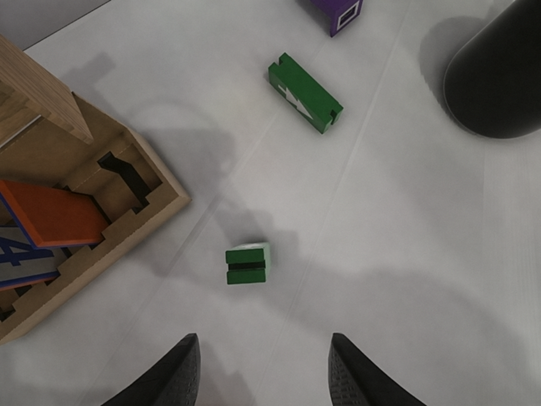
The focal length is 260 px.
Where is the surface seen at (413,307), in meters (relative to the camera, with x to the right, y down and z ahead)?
(0.119, 0.087, 0.213)

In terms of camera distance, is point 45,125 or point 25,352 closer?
point 45,125

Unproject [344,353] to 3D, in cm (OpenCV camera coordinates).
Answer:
(2.5, 5.1, 8.7)

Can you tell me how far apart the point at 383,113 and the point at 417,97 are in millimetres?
34

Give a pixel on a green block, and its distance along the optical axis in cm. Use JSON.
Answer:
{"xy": [244, 256], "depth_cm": 15.4}

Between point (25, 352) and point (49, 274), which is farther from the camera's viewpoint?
point (25, 352)

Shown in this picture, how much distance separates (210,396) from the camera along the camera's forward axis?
214 millimetres

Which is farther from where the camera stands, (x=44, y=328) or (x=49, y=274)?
(x=44, y=328)

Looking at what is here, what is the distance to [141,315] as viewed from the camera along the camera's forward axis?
0.223 meters

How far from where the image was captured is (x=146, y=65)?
0.247m

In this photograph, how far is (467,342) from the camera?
208 millimetres

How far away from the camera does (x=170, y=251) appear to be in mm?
228

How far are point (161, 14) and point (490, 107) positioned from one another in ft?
0.988

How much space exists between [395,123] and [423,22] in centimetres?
10.1

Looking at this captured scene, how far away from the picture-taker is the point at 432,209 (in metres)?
0.220

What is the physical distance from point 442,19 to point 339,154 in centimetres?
16.0

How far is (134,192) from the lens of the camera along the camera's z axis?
8.89 inches

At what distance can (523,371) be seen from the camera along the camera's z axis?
20.4cm
